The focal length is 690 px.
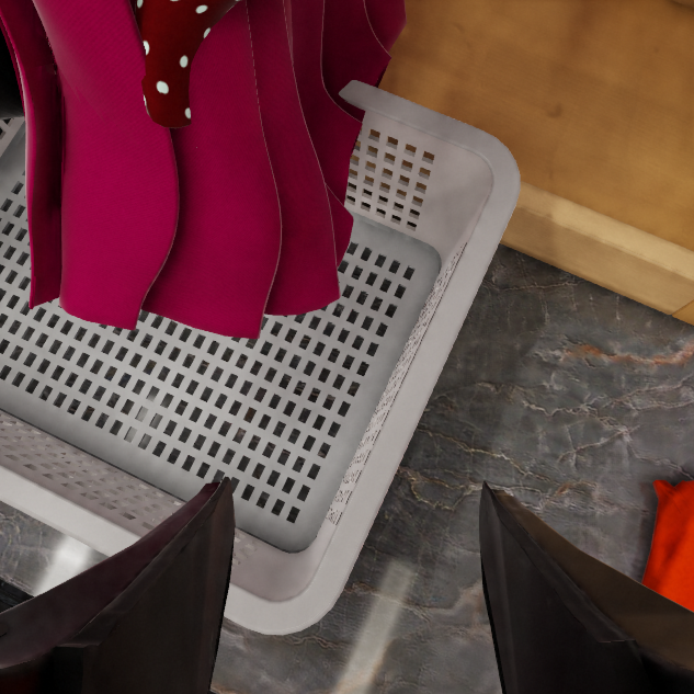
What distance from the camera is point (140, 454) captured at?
0.419m

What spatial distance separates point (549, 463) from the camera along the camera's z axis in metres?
0.418

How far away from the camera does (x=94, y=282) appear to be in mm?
260

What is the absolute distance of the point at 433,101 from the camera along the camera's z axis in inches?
18.61

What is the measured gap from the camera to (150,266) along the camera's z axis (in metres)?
0.249

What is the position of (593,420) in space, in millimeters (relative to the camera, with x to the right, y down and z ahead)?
(151, 45, 424)

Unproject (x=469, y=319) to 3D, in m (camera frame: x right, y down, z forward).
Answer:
(0.078, -0.017, 0.441)

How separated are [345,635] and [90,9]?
0.340 m

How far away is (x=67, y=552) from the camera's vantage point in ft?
1.341

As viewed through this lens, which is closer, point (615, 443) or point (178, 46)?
point (178, 46)

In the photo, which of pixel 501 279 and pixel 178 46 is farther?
pixel 501 279

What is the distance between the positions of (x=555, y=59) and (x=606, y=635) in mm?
480

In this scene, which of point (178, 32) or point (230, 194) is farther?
point (230, 194)

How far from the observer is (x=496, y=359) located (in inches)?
17.10

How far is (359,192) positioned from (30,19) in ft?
0.803

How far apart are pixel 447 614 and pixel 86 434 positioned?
0.790 feet

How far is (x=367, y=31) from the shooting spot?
0.369 m

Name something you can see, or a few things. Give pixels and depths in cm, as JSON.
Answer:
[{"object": "light grey plastic basket", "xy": [296, 559], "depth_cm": 37.8}, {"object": "magenta skirt", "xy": [274, 167], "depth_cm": 25.5}]
